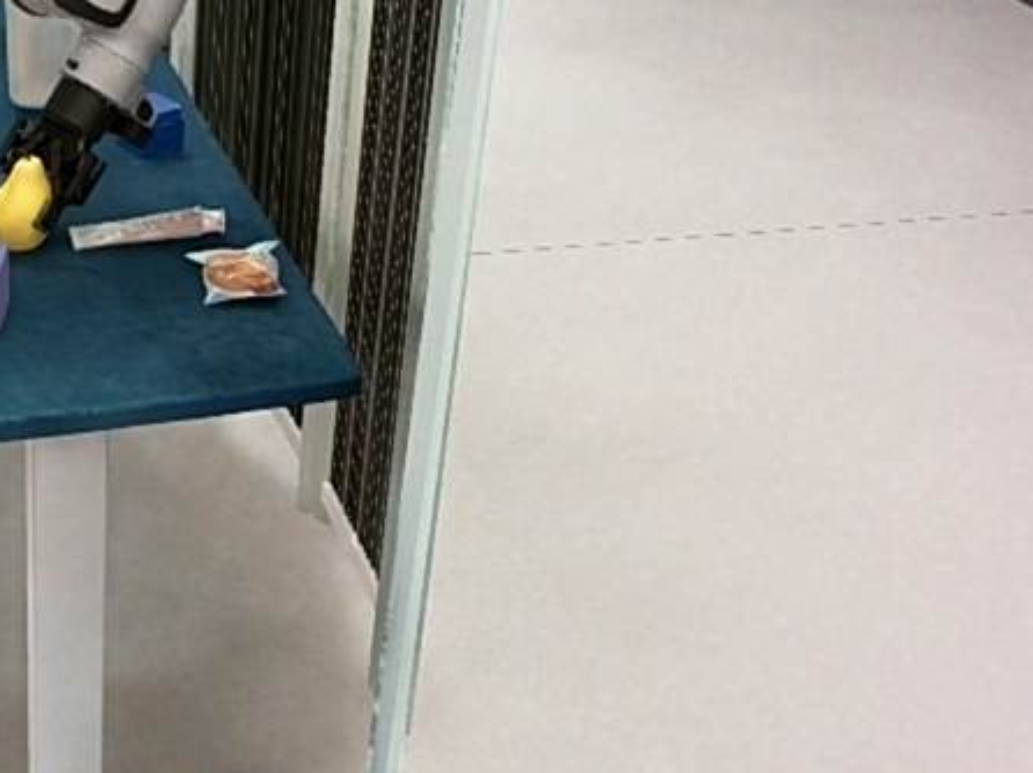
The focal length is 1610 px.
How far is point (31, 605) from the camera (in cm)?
178.8
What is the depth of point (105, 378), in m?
1.605
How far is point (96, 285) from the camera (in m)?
1.771
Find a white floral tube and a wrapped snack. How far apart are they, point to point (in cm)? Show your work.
White floral tube: pixel (110, 230), depth ≈ 186.5 cm
Wrapped snack: pixel (258, 281), depth ≈ 176.3 cm
Gap across the image ≈ 18.2 cm
Depth gap = 186.5 − 176.3 = 10.2 cm
Straight-line distance = √(gap across the image² + depth gap²) = √(18.2² + 10.2²) = 20.9 cm
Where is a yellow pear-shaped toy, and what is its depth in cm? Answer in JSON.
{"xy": [5, 209], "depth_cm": 179.3}
